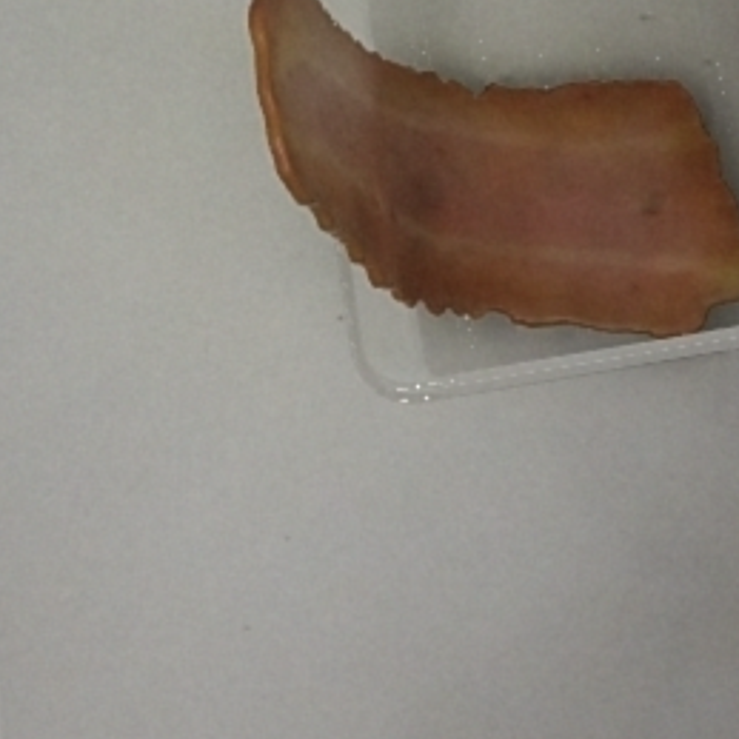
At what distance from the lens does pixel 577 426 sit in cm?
41.6

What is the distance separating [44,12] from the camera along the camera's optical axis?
1.445 ft

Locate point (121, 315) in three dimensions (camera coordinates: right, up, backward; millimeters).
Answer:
(-49, 11, -430)

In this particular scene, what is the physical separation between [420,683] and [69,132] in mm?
129

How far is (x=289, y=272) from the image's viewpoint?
42.7cm

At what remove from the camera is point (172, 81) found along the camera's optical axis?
435 millimetres

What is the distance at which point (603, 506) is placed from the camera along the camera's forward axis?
41.4cm

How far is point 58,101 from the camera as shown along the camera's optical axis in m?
0.438

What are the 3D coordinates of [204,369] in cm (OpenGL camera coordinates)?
(-3.2, 0.0, -42.7)

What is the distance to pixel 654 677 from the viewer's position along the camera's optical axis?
409mm

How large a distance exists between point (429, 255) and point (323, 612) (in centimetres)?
7.1

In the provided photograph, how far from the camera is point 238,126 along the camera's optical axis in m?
0.432
